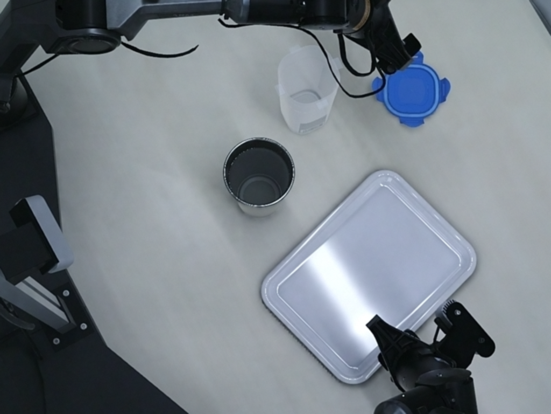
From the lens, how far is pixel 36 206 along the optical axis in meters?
1.12

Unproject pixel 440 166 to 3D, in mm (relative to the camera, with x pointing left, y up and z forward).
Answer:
(-231, 56, 1655)

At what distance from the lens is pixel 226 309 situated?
161.2cm

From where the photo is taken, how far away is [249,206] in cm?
152.5

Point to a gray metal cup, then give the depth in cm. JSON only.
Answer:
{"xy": [247, 165], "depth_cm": 153.2}

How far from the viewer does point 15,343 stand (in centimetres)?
157.8

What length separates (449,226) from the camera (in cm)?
162.5

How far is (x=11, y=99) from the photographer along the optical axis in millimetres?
1529

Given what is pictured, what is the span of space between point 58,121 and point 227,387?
0.44m

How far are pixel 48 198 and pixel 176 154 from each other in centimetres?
18.8

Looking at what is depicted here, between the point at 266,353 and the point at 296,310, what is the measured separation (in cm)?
7.1

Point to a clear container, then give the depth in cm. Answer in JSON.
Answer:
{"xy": [308, 68], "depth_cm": 158.8}

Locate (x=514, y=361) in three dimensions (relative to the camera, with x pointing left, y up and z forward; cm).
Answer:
(-32.4, -20.9, 160.1)

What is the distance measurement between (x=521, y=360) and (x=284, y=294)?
1.090 ft

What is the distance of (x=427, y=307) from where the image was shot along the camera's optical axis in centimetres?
160.5

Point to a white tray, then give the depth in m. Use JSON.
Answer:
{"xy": [393, 280], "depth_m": 1.619}

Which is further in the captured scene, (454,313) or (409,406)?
(454,313)

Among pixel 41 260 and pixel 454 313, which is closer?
pixel 41 260

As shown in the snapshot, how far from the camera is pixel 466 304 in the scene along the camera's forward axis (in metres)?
1.62

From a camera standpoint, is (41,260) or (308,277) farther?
(308,277)
